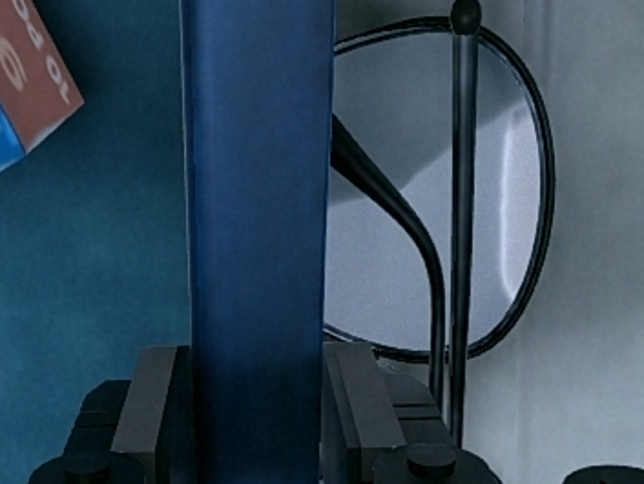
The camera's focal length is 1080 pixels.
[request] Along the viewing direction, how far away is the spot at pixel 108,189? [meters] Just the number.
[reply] 0.249
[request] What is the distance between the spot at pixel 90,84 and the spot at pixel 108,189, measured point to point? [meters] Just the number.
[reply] 0.025
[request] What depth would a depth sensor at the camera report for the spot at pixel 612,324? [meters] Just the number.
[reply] 0.183
